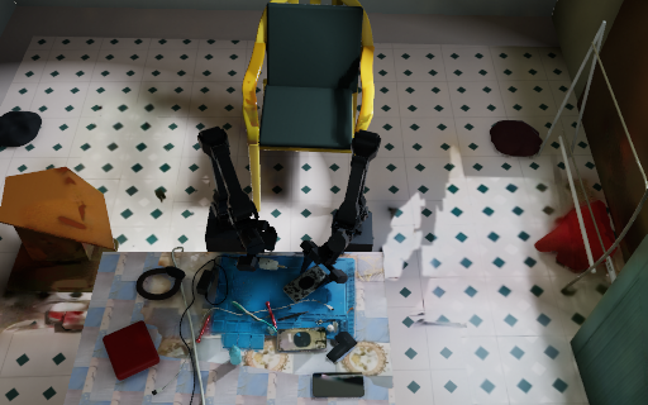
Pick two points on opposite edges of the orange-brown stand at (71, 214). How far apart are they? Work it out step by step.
True size ≈ 39.3 cm
Endpoints: (11, 225), (107, 208)
Size in the image = √((107 − 11)² + (225 − 208)²) = 97 px
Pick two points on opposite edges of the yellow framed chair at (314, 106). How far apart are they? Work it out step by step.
True size ≈ 56.6 cm
Endpoints: (242, 106), (373, 106)
Size in the image = 373 − 242 = 131 px
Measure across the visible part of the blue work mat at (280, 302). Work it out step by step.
True size ≈ 44.2 cm
Endpoints: (215, 300), (354, 305)
Size in the image = √((354 − 215)² + (305 − 300)²) = 139 px
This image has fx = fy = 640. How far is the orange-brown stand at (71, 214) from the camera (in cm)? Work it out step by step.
Depth = focal length × true size ÷ size in the image = 640 × 39.3 ÷ 97 = 259.3 cm
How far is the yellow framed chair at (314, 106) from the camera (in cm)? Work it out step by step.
Depth = focal length × true size ÷ size in the image = 640 × 56.6 ÷ 131 = 276.5 cm
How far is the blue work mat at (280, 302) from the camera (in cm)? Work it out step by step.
Depth = focal length × true size ÷ size in the image = 640 × 44.2 ÷ 139 = 203.5 cm
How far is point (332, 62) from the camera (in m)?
3.00
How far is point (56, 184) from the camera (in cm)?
282.2
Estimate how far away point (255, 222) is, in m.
1.90
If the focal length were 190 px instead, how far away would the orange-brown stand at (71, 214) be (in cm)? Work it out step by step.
Depth = focal length × true size ÷ size in the image = 190 × 39.3 ÷ 97 = 77.0 cm
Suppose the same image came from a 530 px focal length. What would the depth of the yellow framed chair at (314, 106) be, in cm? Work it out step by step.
Depth = focal length × true size ÷ size in the image = 530 × 56.6 ÷ 131 = 229.0 cm
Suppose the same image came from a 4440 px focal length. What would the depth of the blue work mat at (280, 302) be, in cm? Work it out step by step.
Depth = focal length × true size ÷ size in the image = 4440 × 44.2 ÷ 139 = 1411.9 cm
